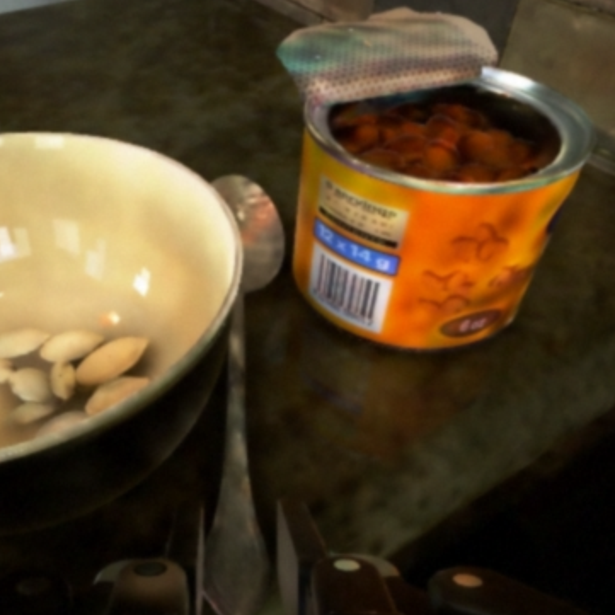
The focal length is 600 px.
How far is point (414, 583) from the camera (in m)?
0.32
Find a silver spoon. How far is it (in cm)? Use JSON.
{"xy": [229, 559], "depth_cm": 14.8}
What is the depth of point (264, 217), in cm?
23.9
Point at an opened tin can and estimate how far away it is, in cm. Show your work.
Position in the image: (363, 237)
Edges: (299, 187), (580, 168)
Span in the image = sqrt((580 - 299)^2 + (187 - 168)^2) = 282 px
True span ≈ 7.8 cm
Distance = focal length * true span / span in the image = 600 * 7.8 / 282 = 16.6 cm
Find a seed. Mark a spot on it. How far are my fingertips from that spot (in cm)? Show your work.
Where the fingertips would meet: at (242, 542), depth ≈ 14.8 cm
Seed: at (80, 339), depth ≈ 18.4 cm
Ahead = object depth - fingertip depth = 18.4 - 14.8 = 3.6 cm
Right of the fingertips ≈ -4.8 cm
Down from the fingertips ≈ -5.1 cm
Distance = sqrt(ahead^2 + right^2 + down^2) = sqrt(3.6^2 + (-4.8)^2 + (-5.1)^2) = 7.9 cm
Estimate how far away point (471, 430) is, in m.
0.18
